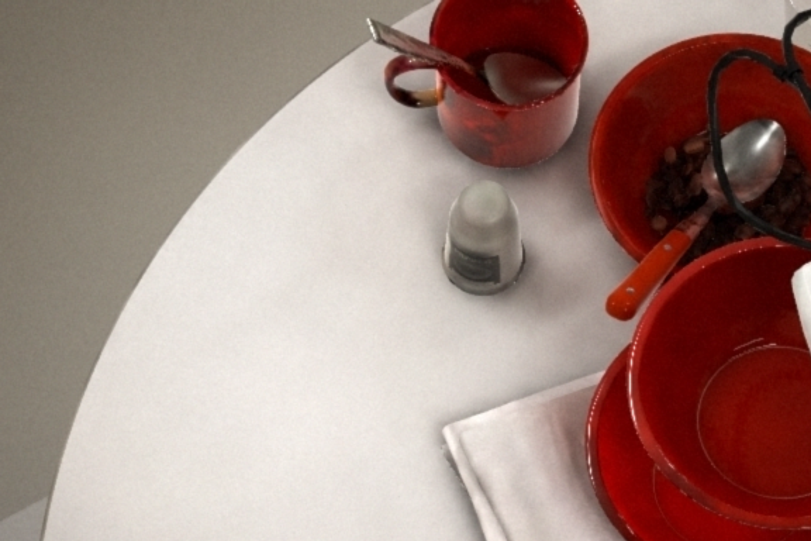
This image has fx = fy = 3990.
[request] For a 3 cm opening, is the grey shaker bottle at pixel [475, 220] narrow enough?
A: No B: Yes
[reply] A
